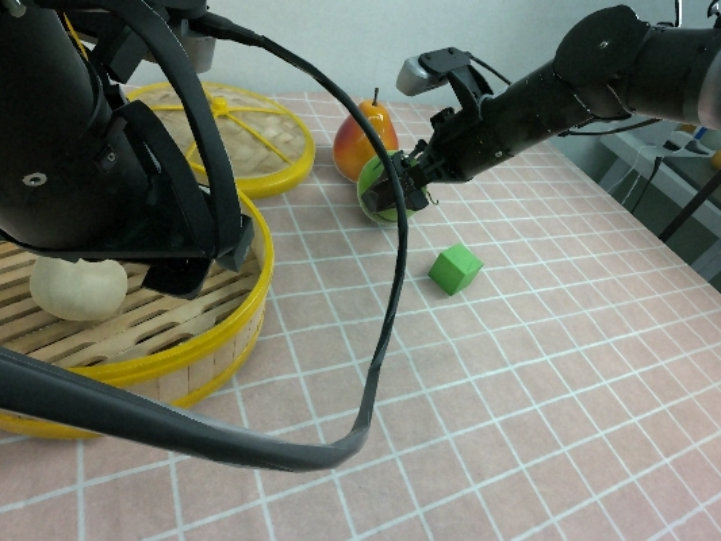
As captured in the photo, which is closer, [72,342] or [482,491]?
[72,342]

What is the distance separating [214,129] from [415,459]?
282 millimetres

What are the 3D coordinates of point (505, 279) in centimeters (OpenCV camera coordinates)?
(16.2, 1.0, 49.8)

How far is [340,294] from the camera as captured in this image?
41.7cm

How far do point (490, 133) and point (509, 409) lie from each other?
0.235 m

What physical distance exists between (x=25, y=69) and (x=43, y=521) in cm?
24.3

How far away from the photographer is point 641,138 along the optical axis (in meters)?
1.025

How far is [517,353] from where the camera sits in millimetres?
422

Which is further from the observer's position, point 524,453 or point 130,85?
point 130,85

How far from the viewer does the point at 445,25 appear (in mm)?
686

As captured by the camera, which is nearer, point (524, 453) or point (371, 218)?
point (524, 453)

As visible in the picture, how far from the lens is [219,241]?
12.5cm

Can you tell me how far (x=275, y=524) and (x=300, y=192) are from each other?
33.4 centimetres

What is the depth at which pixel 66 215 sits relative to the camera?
0.522 ft

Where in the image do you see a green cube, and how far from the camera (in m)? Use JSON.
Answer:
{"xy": [449, 273], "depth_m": 0.445}

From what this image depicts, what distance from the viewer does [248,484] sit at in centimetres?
28.5

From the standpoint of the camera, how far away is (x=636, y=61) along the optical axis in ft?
0.953

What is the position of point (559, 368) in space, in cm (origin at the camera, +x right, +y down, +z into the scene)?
(19.1, 9.4, 42.5)
